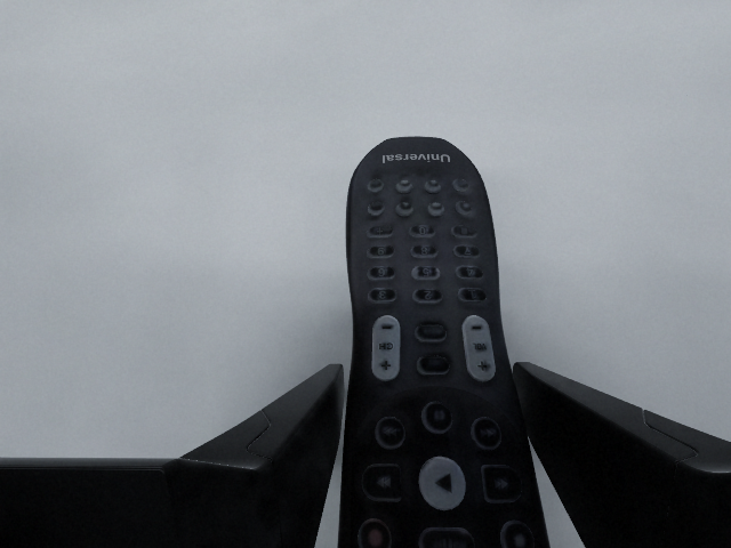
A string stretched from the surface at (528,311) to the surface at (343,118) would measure 6.9 in.
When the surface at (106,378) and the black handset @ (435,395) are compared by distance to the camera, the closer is the black handset @ (435,395).
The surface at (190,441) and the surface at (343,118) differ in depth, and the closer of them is the surface at (190,441).
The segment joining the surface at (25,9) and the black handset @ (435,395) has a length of 23.7 in.
